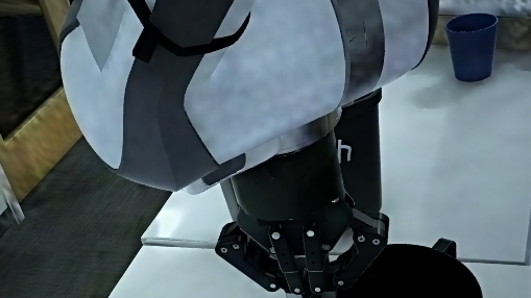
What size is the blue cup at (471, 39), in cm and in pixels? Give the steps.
True span ~ 10.0 cm
Edge pixels: (471, 13), (471, 82)
Span in pixels = 82 - 13 = 69 px
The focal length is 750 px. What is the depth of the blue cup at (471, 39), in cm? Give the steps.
Depth = focal length * true span / span in pixels = 750 * 10.0 / 69 = 108.7 cm
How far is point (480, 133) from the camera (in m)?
0.984
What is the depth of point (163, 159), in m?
0.317
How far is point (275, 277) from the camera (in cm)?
56.9
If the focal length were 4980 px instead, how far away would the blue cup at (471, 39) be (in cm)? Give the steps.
Depth = focal length * true span / span in pixels = 4980 * 10.0 / 69 = 721.7 cm
